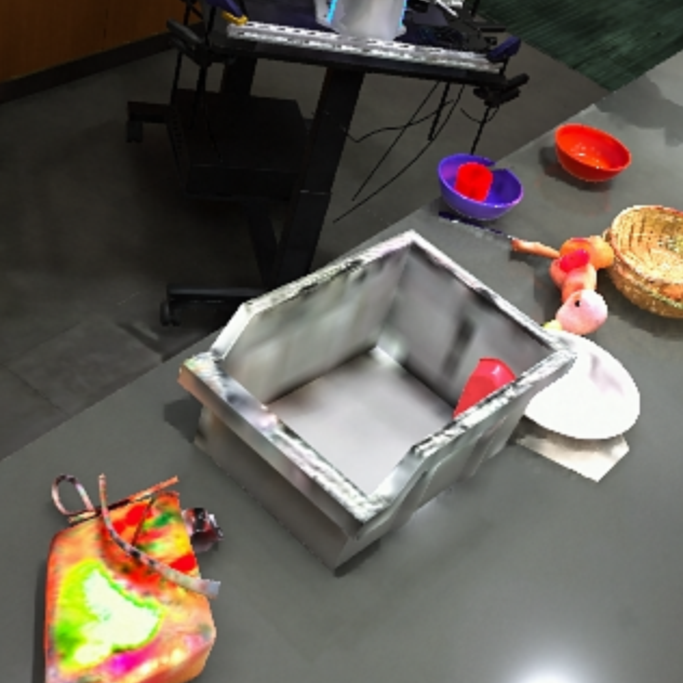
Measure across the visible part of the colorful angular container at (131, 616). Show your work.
Physical size ≈ 14.6 cm
Opposite edges: (45, 613), (213, 620)
Size in pixels = √((213 − 45)² + (620 − 613)²) = 168 px
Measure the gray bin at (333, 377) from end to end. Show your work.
Physical size ≈ 37.3 cm
Opposite edges: (254, 499), (467, 272)
Size in pixels = √((467 − 254)² + (499 − 272)²) = 311 px
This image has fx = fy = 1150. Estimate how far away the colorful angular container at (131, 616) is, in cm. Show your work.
Distance = focal length × physical size / size in pixels = 1150 × 14.6 / 168 = 99.9 cm
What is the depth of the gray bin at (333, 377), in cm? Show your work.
Distance = focal length × physical size / size in pixels = 1150 × 37.3 / 311 = 137.9 cm
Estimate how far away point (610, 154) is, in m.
2.058
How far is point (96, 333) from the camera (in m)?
2.690
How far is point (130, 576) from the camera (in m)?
1.067
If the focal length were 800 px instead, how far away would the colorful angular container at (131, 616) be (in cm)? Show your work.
Distance = focal length × physical size / size in pixels = 800 × 14.6 / 168 = 69.5 cm
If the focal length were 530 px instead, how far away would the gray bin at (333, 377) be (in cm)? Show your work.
Distance = focal length × physical size / size in pixels = 530 × 37.3 / 311 = 63.6 cm
